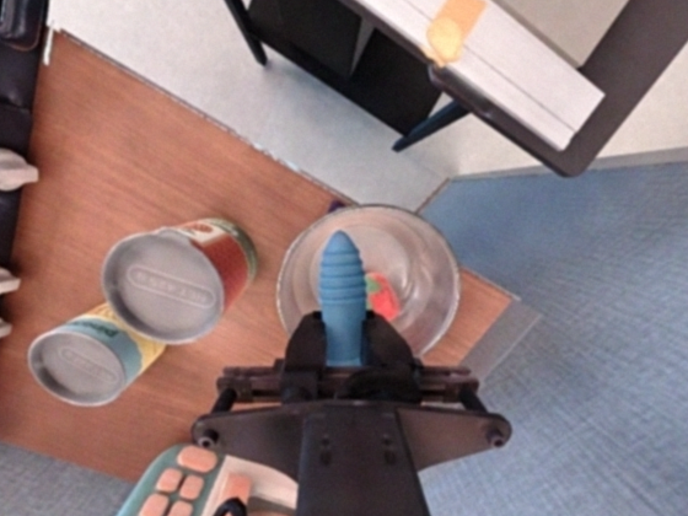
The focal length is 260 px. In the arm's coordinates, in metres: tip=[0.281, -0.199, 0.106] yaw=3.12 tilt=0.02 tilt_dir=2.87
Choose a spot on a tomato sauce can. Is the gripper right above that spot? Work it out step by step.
Tomato sauce can: at (193, 267)
Spot straight below the gripper: (337, 285)
Error right in the image ≈ -0.084 m
Error up in the image ≈ 0.032 m
Image right, in the arm's axes = (cos(yaw), sin(yaw)) = (cos(3.12), sin(3.12)) = (-1.000, 0.022)
Image up, in the arm's axes = (-sin(yaw), cos(yaw)) = (-0.022, -1.000)
Move = error right · image right + error up · image up = -0.084 · (-1.000, 0.022) + 0.032 · (-0.022, -1.000) = (0.083, -0.034) m
New position = tip + move = (0.281, -0.199) + (0.083, -0.034) = (0.364, -0.233) m
Length of the move = √(0.083² + (-0.034)²) = 0.090 m
Lined up (within 0.02 m)? 0.090 ≥ 0.02, so no
